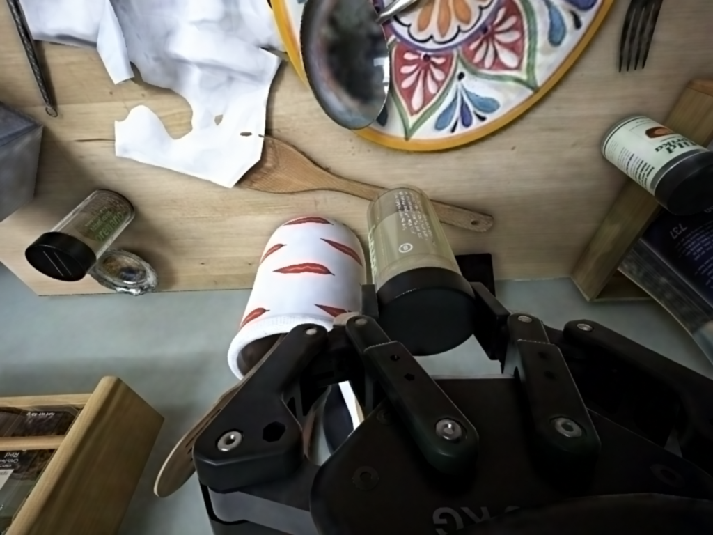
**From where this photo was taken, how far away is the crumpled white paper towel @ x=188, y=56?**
26.7 centimeters

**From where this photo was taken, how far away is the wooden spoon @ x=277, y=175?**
35.5 centimeters

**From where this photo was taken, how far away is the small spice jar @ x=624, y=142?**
30.9 centimeters

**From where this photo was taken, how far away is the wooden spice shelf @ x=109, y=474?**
28.1 centimeters

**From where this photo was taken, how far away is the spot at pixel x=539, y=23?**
26.1 centimeters

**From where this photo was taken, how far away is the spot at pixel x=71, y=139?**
33.3 centimeters

